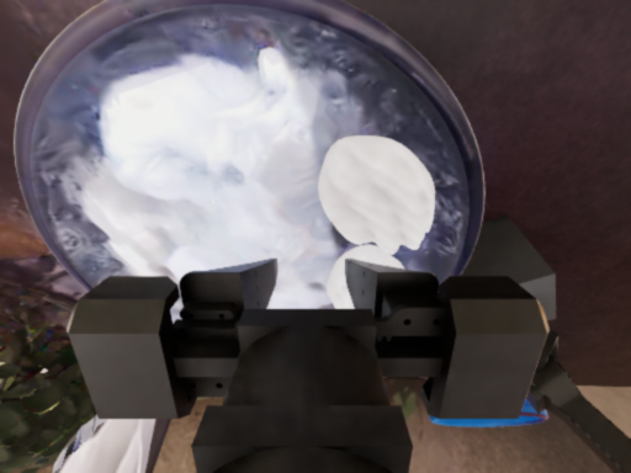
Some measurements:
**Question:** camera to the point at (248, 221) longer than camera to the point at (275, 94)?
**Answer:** Yes

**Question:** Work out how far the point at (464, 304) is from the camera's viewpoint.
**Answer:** 11.4 centimeters.

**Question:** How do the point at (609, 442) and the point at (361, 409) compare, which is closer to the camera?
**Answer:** The point at (361, 409), I think.

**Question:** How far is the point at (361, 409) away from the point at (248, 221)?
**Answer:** ~27.7 centimeters

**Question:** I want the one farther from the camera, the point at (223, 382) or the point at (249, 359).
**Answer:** The point at (223, 382).

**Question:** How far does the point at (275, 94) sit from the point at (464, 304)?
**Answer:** approx 21.9 centimeters

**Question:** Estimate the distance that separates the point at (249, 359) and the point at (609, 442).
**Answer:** I'd say 50.9 centimeters.

